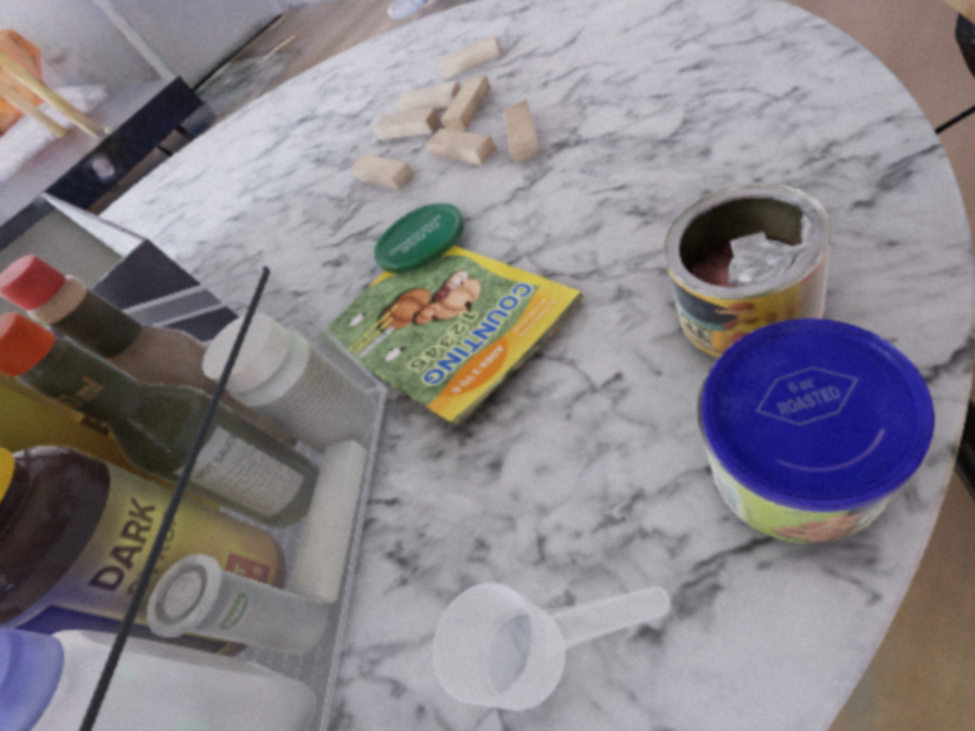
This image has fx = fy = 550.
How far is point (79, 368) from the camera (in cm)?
24.6
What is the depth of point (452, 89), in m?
0.611
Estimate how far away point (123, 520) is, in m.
0.248
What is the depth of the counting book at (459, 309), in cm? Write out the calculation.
True span ≈ 12.7 cm
Edge pixels: (387, 382), (505, 264)
Span in pixels = √((505 - 387)² + (382 - 264)²) = 167 px
Distance from the camera = focal length × true span / span in pixels = 550 × 12.7 / 167 = 41.8 cm
